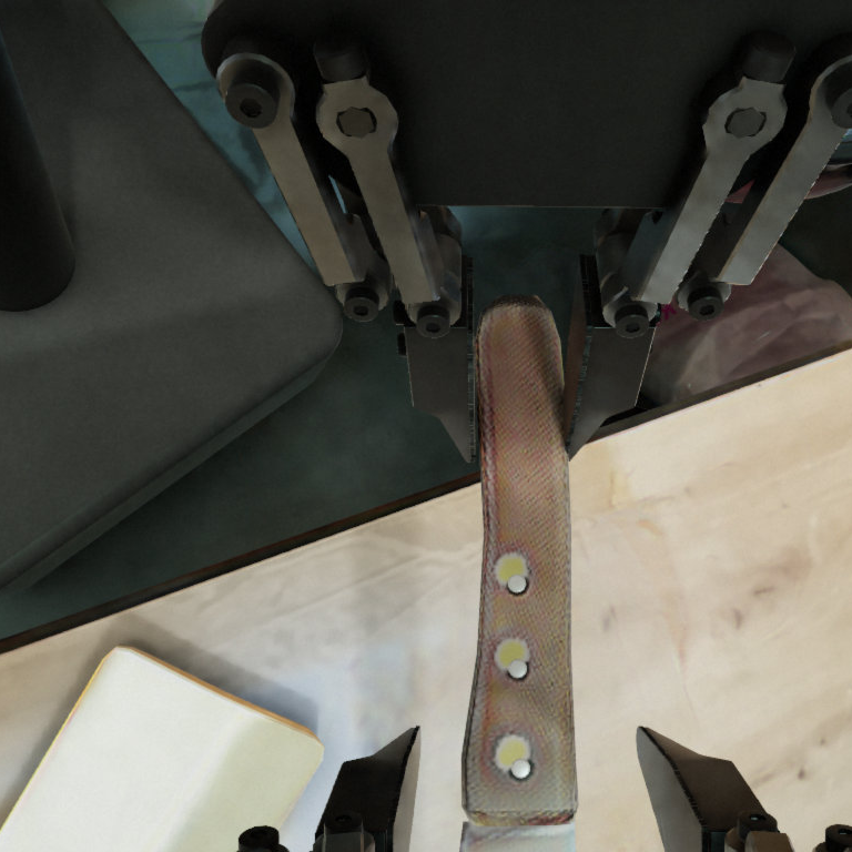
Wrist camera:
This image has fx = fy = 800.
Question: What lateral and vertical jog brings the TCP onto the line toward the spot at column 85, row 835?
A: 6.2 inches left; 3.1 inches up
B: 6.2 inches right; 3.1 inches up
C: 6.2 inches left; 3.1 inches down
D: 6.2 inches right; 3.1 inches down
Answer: C

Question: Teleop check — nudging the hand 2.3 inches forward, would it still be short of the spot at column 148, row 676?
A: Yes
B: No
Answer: A

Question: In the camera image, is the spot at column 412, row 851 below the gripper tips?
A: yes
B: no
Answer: A

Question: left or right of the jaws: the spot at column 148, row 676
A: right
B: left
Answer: B

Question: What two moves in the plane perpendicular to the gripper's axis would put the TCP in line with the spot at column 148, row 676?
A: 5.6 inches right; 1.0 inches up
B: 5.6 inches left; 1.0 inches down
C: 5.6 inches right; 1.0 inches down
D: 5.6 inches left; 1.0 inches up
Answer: B

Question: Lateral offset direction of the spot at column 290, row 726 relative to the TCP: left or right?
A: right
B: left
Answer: B

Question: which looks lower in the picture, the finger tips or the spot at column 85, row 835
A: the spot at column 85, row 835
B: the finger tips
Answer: A

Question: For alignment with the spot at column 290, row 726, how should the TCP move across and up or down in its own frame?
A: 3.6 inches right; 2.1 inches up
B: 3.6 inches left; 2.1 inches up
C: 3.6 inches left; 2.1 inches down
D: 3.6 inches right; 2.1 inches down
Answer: C

